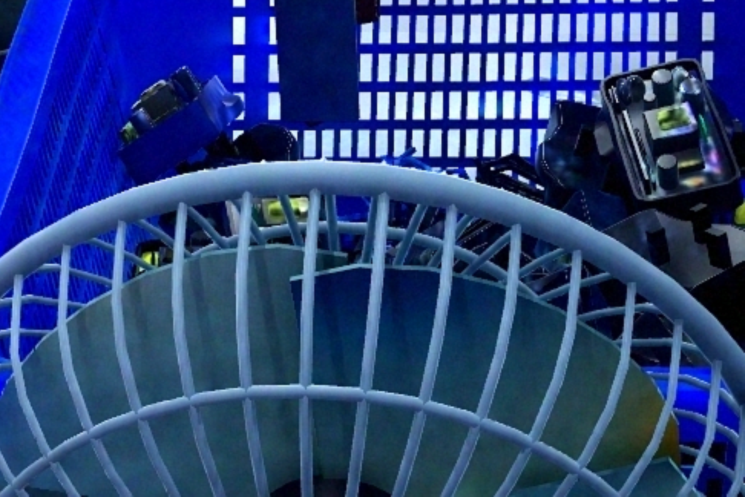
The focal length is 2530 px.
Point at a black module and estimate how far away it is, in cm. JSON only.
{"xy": [661, 129], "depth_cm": 104.3}
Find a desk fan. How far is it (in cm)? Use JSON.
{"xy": [339, 376], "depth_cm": 65.0}
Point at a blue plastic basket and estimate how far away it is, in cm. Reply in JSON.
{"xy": [72, 34], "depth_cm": 108.4}
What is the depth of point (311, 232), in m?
0.61
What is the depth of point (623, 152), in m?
1.05
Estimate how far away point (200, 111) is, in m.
1.10
